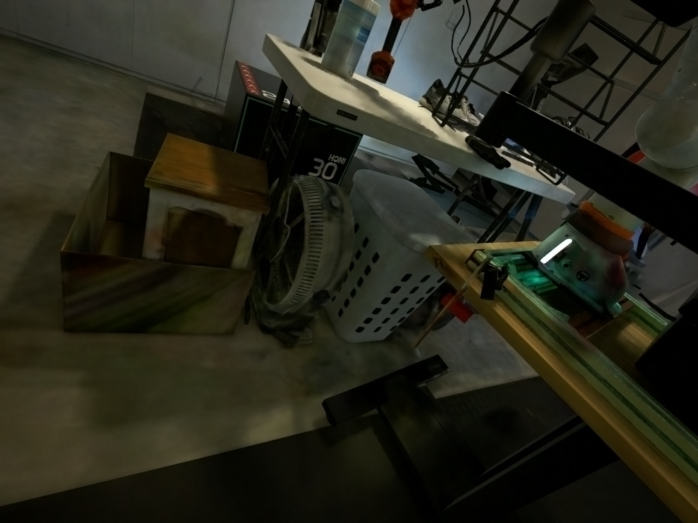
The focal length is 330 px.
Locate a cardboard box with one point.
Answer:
(137,296)

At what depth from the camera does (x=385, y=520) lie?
93.3 cm

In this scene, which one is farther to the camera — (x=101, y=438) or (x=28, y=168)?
(x=28, y=168)

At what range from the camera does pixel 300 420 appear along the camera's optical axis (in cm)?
105.5

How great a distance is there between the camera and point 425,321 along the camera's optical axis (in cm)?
160.0

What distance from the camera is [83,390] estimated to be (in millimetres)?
869

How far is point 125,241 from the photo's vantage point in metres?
1.293

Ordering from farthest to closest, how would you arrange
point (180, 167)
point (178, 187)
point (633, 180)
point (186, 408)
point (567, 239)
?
1. point (186, 408)
2. point (180, 167)
3. point (178, 187)
4. point (567, 239)
5. point (633, 180)

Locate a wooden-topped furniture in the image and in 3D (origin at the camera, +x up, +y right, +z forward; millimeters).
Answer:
(191, 180), at (207, -400, 840)

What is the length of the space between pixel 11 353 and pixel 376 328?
111.6 centimetres

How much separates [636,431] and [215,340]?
1.102 m

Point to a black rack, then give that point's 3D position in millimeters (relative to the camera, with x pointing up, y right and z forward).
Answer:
[660, 64], at (612, 964, 1024)

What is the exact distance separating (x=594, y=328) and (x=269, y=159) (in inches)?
73.92

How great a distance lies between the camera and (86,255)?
820mm

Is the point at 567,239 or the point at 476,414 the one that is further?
the point at 476,414

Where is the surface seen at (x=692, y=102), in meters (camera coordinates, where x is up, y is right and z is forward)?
(0.262, 0.564, 0.543)

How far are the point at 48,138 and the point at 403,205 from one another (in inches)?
67.28

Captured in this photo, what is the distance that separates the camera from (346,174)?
9.332 feet

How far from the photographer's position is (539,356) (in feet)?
1.818

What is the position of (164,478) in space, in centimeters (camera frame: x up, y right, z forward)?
(-52.5, -44.5, 79.9)
